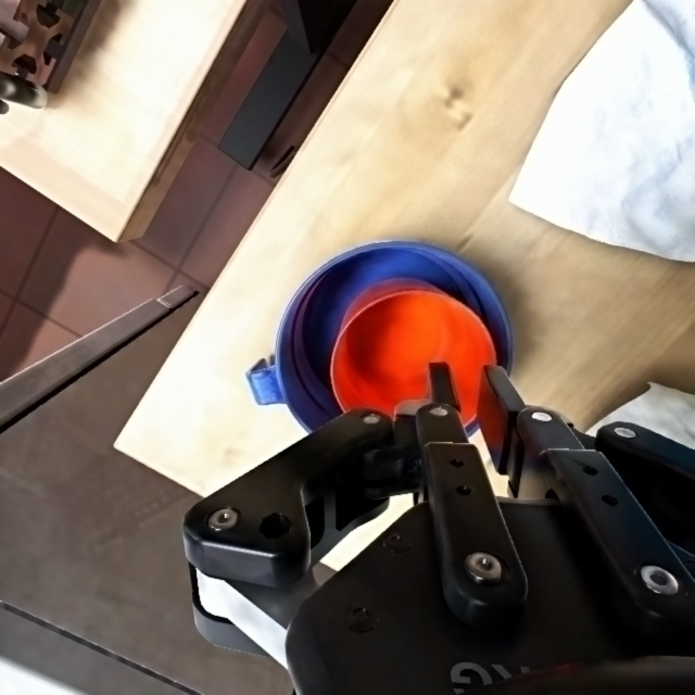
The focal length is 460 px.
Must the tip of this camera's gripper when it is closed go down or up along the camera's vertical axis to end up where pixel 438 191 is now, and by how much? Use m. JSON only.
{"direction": "up", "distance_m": 0.094}

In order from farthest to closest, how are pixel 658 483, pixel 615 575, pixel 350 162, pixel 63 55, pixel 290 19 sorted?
pixel 290 19 → pixel 63 55 → pixel 350 162 → pixel 658 483 → pixel 615 575

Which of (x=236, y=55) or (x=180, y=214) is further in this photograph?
(x=180, y=214)

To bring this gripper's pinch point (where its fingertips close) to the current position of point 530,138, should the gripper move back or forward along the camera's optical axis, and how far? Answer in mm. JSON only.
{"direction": "forward", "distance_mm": 56}

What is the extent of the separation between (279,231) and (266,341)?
0.061 meters

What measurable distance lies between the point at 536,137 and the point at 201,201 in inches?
39.52

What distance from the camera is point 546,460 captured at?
100 mm

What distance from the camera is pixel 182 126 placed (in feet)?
0.899

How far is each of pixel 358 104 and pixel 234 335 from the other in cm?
13.4

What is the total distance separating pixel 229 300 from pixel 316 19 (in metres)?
0.757

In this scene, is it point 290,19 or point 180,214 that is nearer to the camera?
point 290,19

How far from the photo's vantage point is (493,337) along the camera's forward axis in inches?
8.72

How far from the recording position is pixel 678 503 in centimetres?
10.9

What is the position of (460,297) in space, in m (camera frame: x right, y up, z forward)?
(0.060, 0.027, 0.245)

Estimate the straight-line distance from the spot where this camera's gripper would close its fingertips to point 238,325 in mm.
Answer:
136

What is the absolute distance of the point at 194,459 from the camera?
0.282 m

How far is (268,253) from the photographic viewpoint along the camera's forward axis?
0.794 feet

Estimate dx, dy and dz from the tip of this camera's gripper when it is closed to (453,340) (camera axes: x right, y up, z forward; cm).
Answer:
(1.5, 1.9, 7.8)

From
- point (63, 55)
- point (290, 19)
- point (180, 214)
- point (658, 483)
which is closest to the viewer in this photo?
point (658, 483)

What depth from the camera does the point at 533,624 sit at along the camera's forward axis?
6.7cm

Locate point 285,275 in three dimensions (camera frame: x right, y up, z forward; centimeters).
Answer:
(-3.3, 3.9, 24.6)

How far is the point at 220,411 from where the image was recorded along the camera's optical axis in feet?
0.891

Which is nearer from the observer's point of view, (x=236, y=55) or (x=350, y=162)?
(x=350, y=162)

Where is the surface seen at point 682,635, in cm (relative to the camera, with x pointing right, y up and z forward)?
(4.6, -3.9, 6.3)

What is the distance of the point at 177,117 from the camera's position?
0.268 m

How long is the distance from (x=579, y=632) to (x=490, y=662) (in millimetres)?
15
